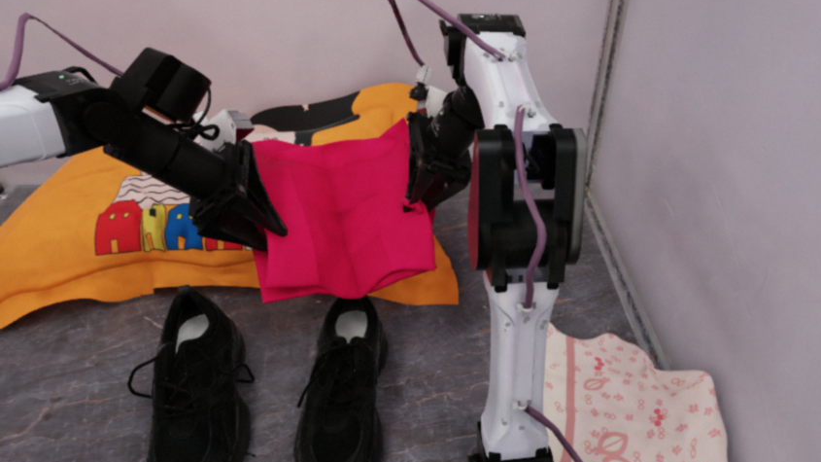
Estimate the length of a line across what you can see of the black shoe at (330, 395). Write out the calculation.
Physical span ≈ 9.1 cm
Edges: (302, 393), (376, 399)
Apparent span = √((376 - 302)² + (399 - 393)²) = 74 px
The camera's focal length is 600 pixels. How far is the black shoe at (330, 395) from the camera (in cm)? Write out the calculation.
Distance from the camera = focal length × physical span / apparent span = 600 × 9.1 / 74 = 73.8 cm
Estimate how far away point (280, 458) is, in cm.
74.5
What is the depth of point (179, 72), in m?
0.630
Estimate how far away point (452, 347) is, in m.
0.904
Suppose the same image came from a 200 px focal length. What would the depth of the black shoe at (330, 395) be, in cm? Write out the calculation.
Distance from the camera = focal length × physical span / apparent span = 200 × 9.1 / 74 = 24.6 cm
